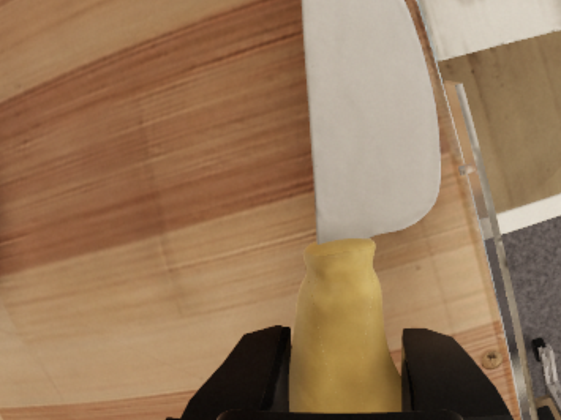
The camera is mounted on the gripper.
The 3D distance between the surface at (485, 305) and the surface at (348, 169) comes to 85 millimeters.
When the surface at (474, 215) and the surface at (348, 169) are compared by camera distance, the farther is the surface at (474, 215).
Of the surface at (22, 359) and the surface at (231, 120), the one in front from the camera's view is the surface at (231, 120).
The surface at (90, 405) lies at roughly 197 millimeters from the camera.
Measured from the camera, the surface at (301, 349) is 108 millimeters away.
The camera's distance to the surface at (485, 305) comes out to 159 millimeters.
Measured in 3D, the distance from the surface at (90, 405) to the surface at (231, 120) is 133 millimeters.
